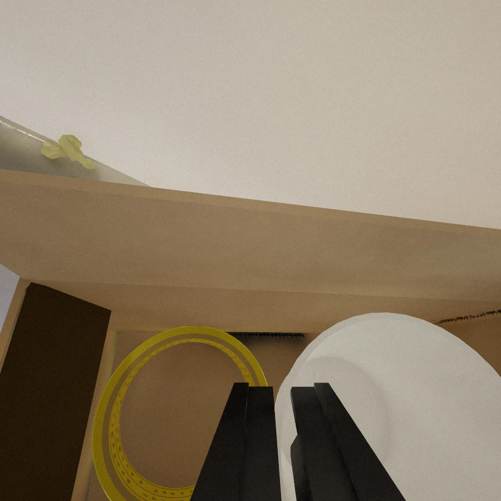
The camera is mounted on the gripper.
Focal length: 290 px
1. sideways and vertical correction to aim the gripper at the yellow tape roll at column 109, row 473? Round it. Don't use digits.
Three inches to the left, two inches down
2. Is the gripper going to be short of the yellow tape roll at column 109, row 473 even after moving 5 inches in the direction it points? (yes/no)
No
